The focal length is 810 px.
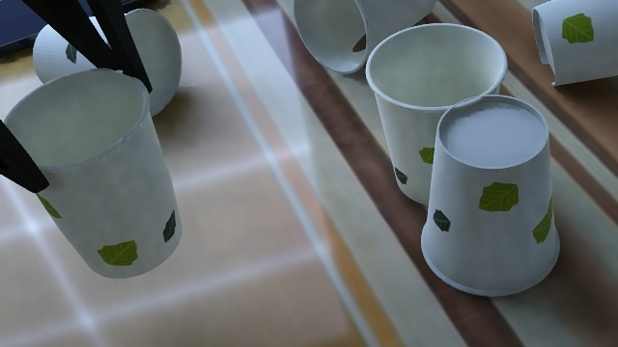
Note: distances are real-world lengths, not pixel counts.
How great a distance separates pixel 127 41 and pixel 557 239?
24.4 centimetres

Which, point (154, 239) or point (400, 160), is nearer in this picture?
point (154, 239)

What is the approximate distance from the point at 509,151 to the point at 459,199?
0.032 metres

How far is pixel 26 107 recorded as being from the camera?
371 millimetres

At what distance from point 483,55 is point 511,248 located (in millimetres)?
111

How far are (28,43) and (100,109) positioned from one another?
28.1 cm

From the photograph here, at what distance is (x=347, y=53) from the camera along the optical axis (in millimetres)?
578

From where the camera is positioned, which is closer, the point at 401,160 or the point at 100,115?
the point at 100,115

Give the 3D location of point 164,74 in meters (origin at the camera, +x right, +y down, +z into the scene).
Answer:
(-0.103, -0.070, 0.578)

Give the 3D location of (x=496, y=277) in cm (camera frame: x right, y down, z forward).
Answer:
(9.5, 5.2, 40.9)

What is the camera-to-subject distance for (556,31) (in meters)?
0.491

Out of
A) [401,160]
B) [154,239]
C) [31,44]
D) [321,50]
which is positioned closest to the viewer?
[154,239]

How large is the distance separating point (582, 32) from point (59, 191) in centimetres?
31.9

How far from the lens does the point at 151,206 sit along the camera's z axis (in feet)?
1.215

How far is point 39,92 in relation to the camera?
1.225 ft

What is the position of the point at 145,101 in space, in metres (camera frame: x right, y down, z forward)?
(-0.071, -0.031, 0.353)

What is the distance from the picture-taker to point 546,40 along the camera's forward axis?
0.528 m

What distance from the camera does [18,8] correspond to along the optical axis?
666mm

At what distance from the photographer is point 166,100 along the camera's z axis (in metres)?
0.567

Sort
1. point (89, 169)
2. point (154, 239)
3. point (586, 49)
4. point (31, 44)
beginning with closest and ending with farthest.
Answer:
point (89, 169)
point (154, 239)
point (586, 49)
point (31, 44)

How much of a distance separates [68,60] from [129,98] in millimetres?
181

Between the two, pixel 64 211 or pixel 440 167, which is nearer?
pixel 64 211

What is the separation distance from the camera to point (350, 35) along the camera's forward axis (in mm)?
589
